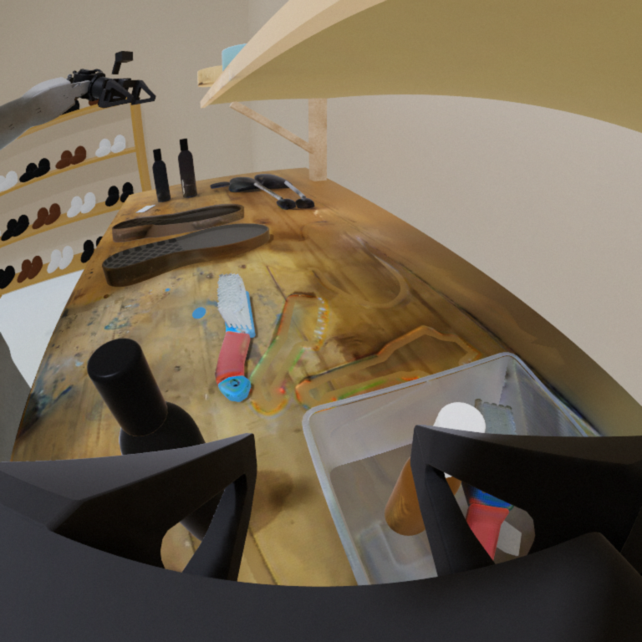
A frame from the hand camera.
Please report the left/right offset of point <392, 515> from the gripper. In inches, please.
1.5 in right.

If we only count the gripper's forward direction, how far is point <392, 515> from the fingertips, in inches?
2.3 in.

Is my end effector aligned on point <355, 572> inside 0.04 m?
No.

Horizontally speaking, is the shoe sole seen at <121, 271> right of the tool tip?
No.

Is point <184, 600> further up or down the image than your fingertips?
Down.

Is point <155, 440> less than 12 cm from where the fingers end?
Yes.

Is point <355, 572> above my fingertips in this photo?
No.

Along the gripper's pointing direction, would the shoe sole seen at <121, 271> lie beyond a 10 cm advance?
Yes.

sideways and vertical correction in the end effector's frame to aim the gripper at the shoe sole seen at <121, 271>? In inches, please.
11.2 in left and 2.5 in up.

